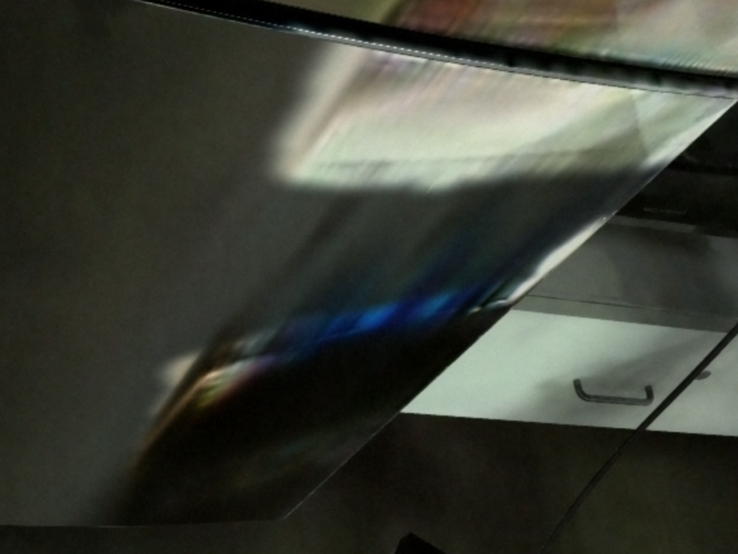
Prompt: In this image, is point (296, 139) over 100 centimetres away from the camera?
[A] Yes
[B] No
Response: B

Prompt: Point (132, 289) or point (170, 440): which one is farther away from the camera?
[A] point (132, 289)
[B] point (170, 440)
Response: B

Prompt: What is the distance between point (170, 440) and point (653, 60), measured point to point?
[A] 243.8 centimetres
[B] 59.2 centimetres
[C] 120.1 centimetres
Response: B

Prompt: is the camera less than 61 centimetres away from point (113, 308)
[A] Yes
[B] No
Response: B

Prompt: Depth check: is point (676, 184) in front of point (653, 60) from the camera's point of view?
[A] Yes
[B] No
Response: B

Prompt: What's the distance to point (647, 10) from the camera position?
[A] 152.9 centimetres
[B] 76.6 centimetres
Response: B

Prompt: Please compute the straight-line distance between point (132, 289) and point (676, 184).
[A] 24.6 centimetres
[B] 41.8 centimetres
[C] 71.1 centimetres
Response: C

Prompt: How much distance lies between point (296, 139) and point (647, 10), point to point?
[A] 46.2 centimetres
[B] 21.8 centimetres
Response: B

